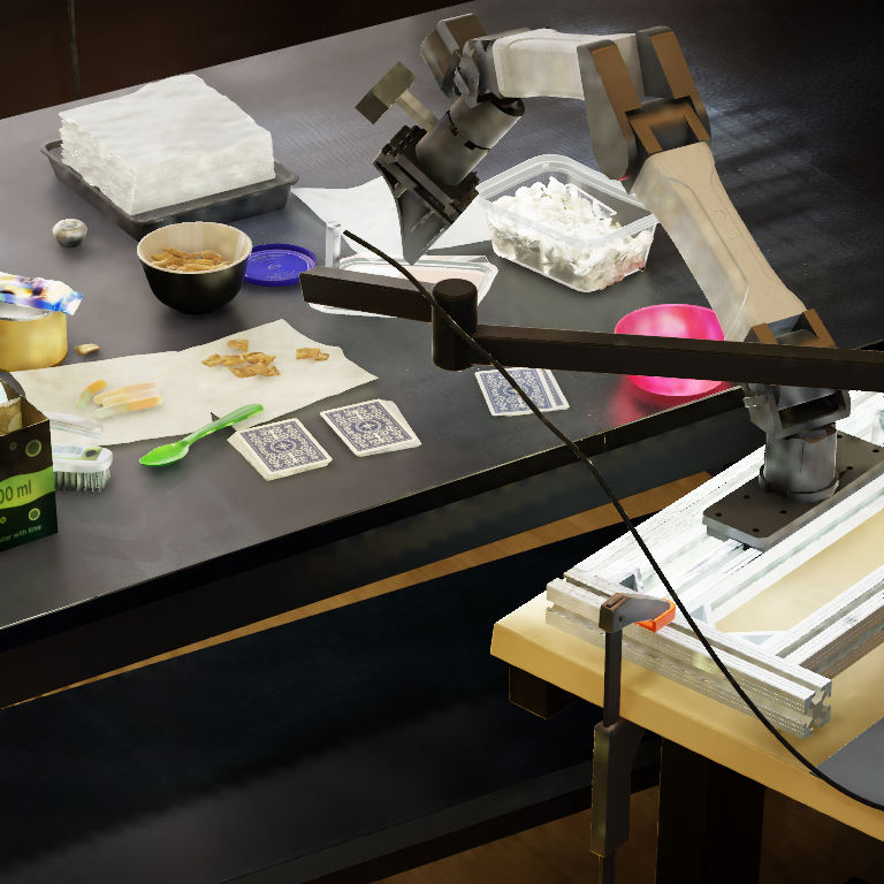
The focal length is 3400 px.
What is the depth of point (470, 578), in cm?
352.6
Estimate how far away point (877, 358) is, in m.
2.457
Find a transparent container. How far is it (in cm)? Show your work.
Location: (603, 259)
Endpoints: (481, 183), (646, 257)
Apparent size = sqrt((646 - 481)**2 + (257 - 183)**2) = 181 px
Real size ~ 18.9 cm
Depth = focal length * real size / apparent size = 3400 * 18.9 / 181 = 355.0 cm
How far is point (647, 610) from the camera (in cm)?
280.7
